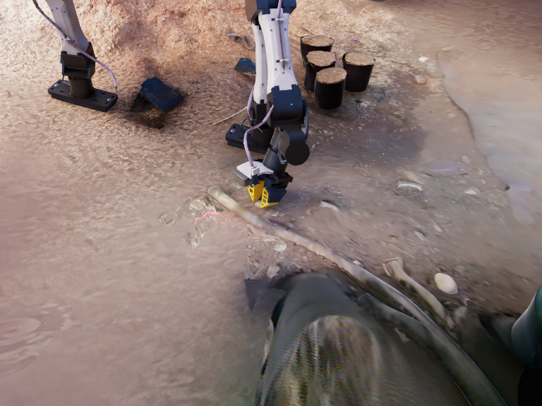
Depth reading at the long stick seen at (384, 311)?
1.06 metres
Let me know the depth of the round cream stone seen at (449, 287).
1.14 metres
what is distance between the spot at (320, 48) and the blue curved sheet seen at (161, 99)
0.53 metres
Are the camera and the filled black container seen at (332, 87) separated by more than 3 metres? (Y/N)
N
